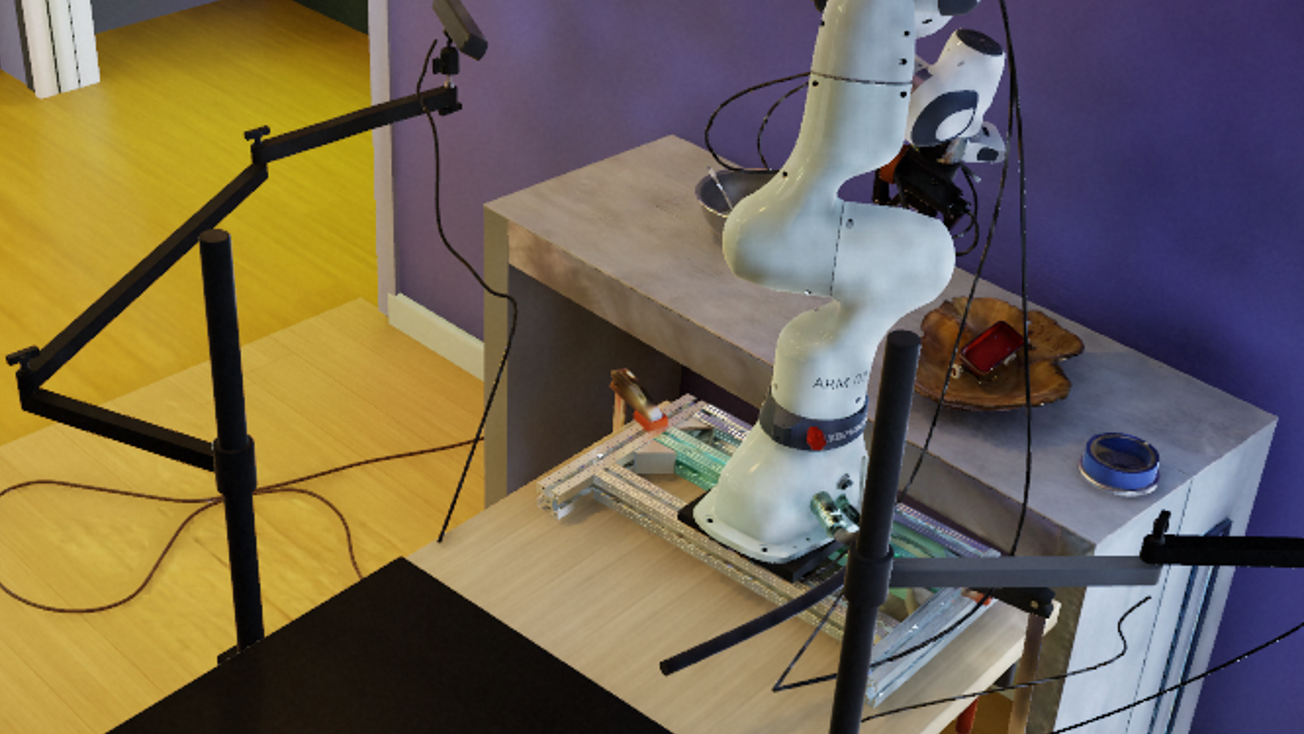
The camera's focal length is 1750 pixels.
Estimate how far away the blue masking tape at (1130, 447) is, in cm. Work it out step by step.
Physical span ≈ 9.1 cm
Edge pixels: (1085, 451), (1156, 469)
Span in the image = √((1156 - 1085)² + (469 - 451)²) = 73 px
Distance from the camera = focal length · physical span / span in the image = 1750 · 9.1 / 73 = 218.2 cm
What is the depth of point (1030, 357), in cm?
251.3
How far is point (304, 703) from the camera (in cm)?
174.4
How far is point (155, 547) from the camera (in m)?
3.371
